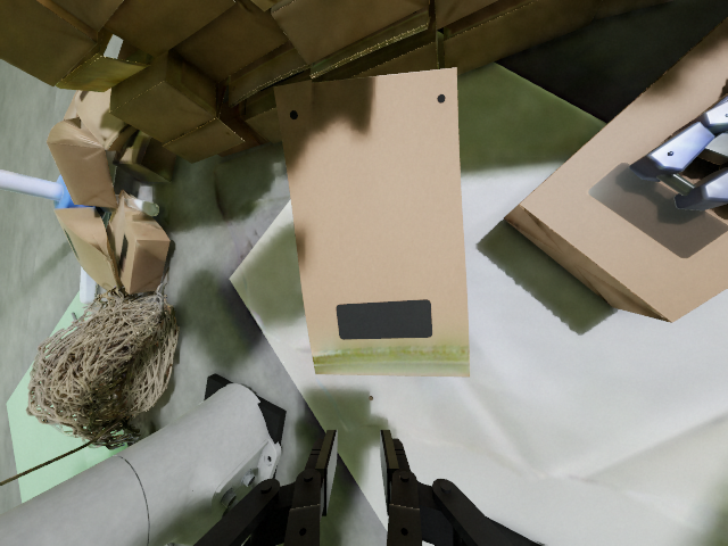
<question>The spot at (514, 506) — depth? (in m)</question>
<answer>The camera is 0.226 m from the spot at (514, 506).</answer>
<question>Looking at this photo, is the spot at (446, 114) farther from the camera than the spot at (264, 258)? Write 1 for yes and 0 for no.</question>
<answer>0</answer>
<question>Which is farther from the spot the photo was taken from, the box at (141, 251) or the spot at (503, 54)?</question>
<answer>The box at (141, 251) is deeper.</answer>
